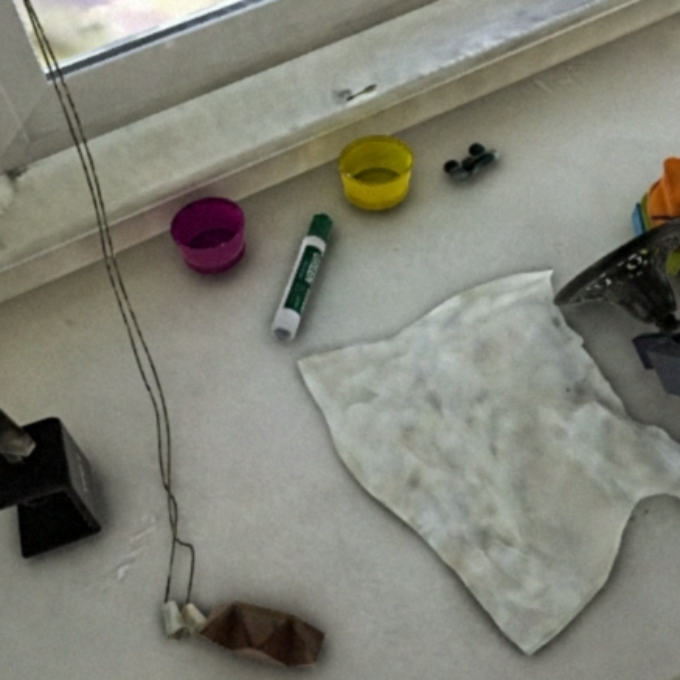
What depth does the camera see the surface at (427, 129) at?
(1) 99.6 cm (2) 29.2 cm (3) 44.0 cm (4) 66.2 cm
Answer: 4
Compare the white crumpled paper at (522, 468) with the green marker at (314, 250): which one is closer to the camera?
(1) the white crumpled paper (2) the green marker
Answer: 1
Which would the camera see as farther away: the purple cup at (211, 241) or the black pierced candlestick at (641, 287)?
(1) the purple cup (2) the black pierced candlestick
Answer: 1
